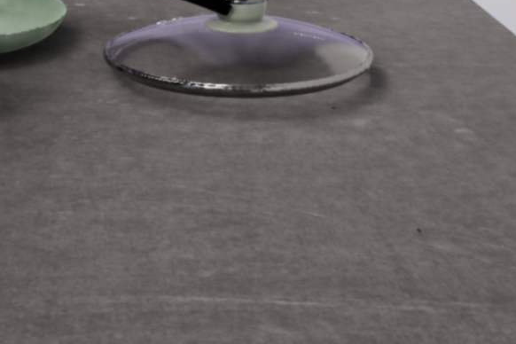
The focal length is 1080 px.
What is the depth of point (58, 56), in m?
0.957
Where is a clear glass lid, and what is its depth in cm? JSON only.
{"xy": [251, 64], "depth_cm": 87.0}
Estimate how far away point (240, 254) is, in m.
0.633
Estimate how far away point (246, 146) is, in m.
0.791
